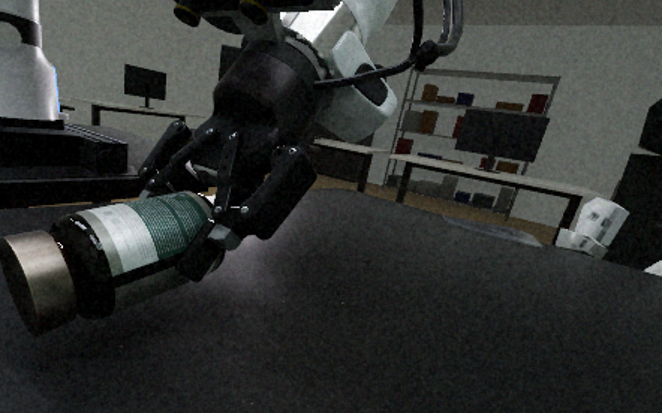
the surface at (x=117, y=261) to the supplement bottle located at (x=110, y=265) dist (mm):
4
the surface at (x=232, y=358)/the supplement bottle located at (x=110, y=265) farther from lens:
surface at (x=232, y=358)
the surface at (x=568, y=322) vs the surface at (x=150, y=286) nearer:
surface at (x=150, y=286)
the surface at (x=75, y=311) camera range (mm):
155
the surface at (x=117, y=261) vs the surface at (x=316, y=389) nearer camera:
surface at (x=117, y=261)
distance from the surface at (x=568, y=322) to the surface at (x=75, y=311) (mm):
435
